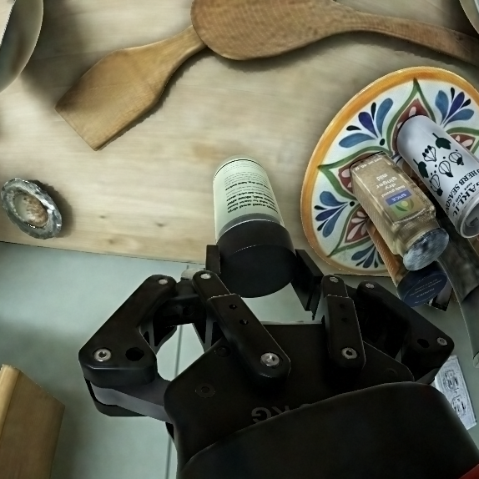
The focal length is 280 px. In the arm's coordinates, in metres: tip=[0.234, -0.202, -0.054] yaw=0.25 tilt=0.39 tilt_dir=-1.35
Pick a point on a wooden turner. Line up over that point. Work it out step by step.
Wooden turner: at (119, 72)
Spot straight below the gripper: (251, 233)
Offset right in the image ≈ -0.106 m
Offset up in the image ≈ 0.092 m
Image right, in the arm's axes = (cos(yaw), sin(yaw)) = (cos(0.25), sin(0.25)) = (0.969, 0.247)
Image up, in the arm's axes = (-sin(yaw), cos(yaw)) = (-0.247, 0.969)
Move = offset right · image right + offset up · image up = -0.106 · (0.969, 0.247) + 0.092 · (-0.247, 0.969) = (-0.125, 0.063) m
Goal = tip + move = (0.234, -0.202) + (-0.125, 0.063) = (0.109, -0.139) m
Length of the move = √((-0.125)² + 0.063²) = 0.140 m
Lined up to begin with (within 0.02 m)? 0.140 ≥ 0.02, so no
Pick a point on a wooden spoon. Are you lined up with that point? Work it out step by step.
Wooden spoon: at (257, 24)
Spot straight below the gripper: (251, 233)
Offset right in the image ≈ -0.003 m
Offset up in the image ≈ 0.133 m
Image right, in the arm's axes = (cos(yaw), sin(yaw)) = (cos(0.25), sin(0.25)) = (0.969, 0.247)
Image up, in the arm's axes = (-sin(yaw), cos(yaw)) = (-0.247, 0.969)
Move = offset right · image right + offset up · image up = -0.003 · (0.969, 0.247) + 0.133 · (-0.247, 0.969) = (-0.036, 0.128) m
Goal = tip + move = (0.234, -0.202) + (-0.036, 0.128) = (0.198, -0.074) m
Length of the move = √((-0.036)² + 0.128²) = 0.133 m
Lined up (within 0.02 m)? 0.133 ≥ 0.02, so no
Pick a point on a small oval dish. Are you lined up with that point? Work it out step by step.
Small oval dish: at (25, 211)
Spot straight below the gripper: (251, 233)
Offset right in the image ≈ -0.252 m
Offset up in the image ≈ -0.056 m, ignoring height (the point only appears above the landing spot because of the viewpoint)
Image right, in the arm's axes = (cos(yaw), sin(yaw)) = (cos(0.25), sin(0.25)) = (0.969, 0.247)
Image up, in the arm's axes = (-sin(yaw), cos(yaw)) = (-0.247, 0.969)
Move = offset right · image right + offset up · image up = -0.252 · (0.969, 0.247) + (-0.056) · (-0.247, 0.969) = (-0.230, -0.117) m
Goal = tip + move = (0.234, -0.202) + (-0.230, -0.117) = (0.004, -0.319) m
Length of the move = √((-0.230)² + (-0.117)²) = 0.258 m
Lined up (within 0.02 m)? 0.258 ≥ 0.02, so no
